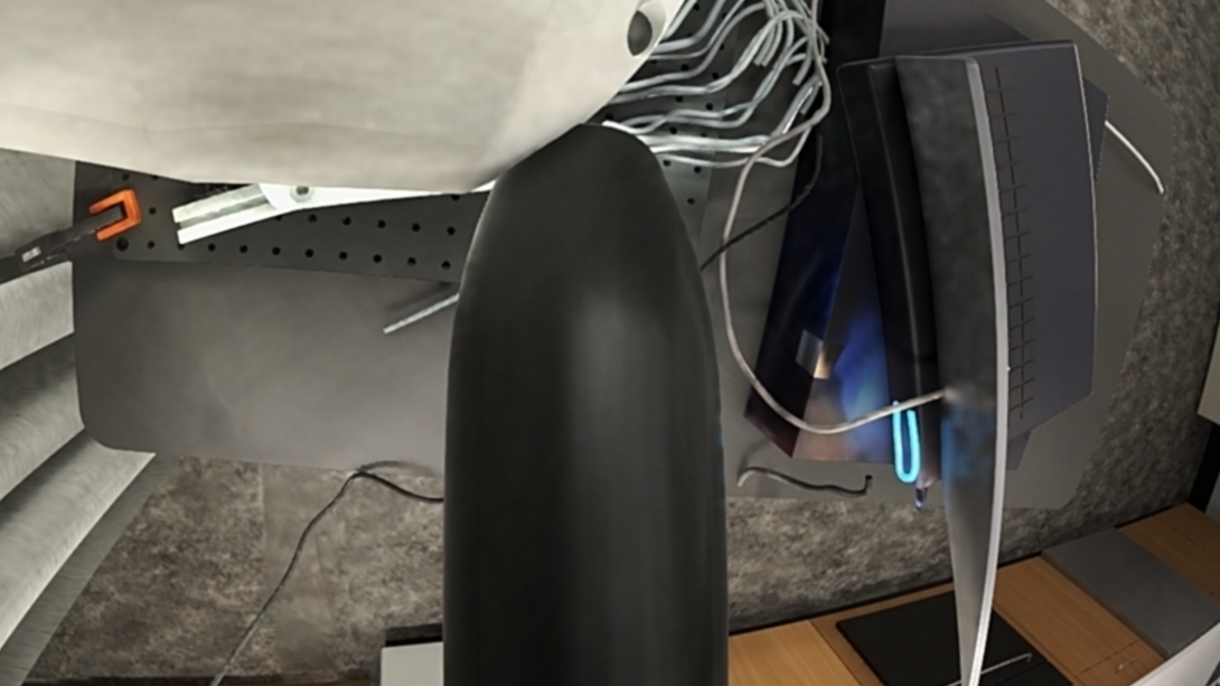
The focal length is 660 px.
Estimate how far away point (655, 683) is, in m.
0.069
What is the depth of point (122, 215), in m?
0.379
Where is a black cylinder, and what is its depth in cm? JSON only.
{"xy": [552, 393], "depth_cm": 7.4}
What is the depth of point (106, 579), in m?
1.490
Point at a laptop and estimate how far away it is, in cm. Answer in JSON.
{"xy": [992, 162], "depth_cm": 17.6}
